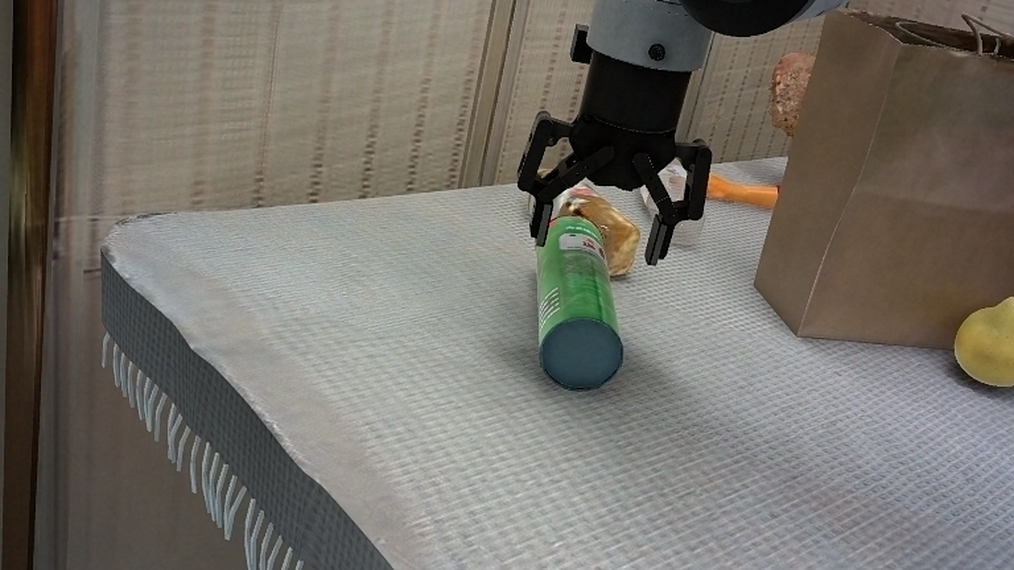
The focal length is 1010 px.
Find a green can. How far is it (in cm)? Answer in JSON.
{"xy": [578, 339], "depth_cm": 76.1}
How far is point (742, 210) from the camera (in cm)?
124.2
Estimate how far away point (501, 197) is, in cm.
112.4
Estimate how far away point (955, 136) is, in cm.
88.6
